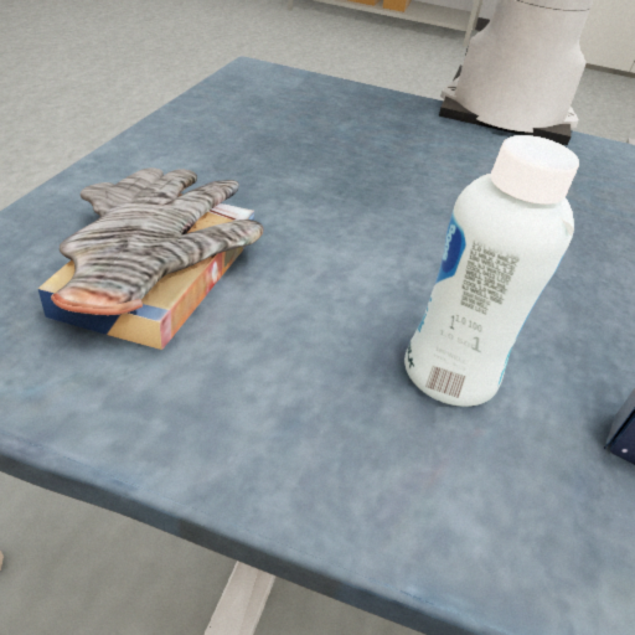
Tell me the distance from the viewpoint to the striped knitted glove at (109, 252). -> 40.4 centimeters or so.
Tell me the distance from the viewpoint to pixel (600, 371). -> 42.4 centimeters or so.
Tell me the distance from the viewpoint to pixel (497, 179). -> 30.0 centimeters or so.
Tell me the distance from the viewpoint to pixel (486, 236). -> 30.1 centimeters or so.
Tell me the distance from the viewpoint to pixel (546, 552). -> 31.0 centimeters or so.
Tell me the distance from the viewpoint to pixel (422, 144). -> 69.6 centimeters or so.
